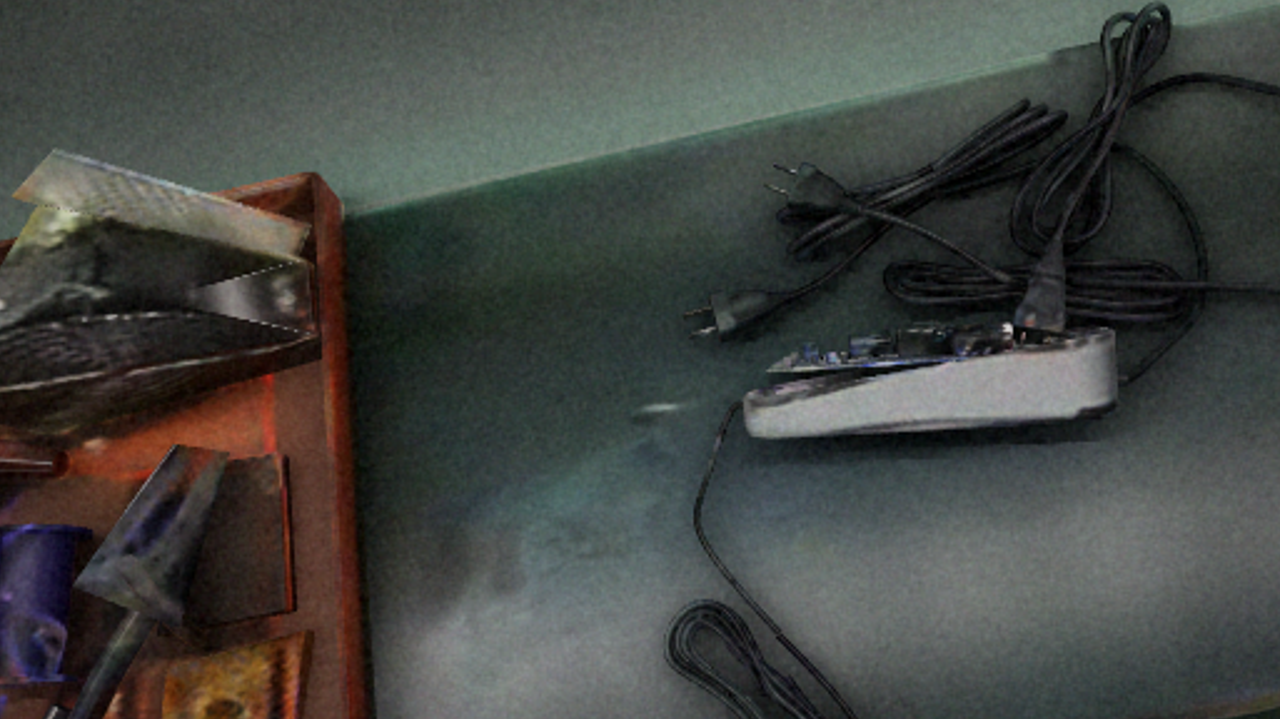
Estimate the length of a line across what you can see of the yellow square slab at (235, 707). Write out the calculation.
Real span ≈ 7.9 cm
Edge pixels: (162, 716), (306, 699)
Apparent span = √((306 − 162)² + (716 − 699)²) = 145 px
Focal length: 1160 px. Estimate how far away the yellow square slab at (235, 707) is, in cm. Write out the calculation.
Distance from the camera = focal length × real span ÷ apparent span = 1160 × 7.9 ÷ 145 = 63.2 cm
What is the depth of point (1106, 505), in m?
0.608
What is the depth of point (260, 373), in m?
0.684
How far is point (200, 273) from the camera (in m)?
0.642
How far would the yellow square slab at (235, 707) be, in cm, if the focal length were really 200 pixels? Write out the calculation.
Distance from the camera = focal length × real span ÷ apparent span = 200 × 7.9 ÷ 145 = 10.9 cm
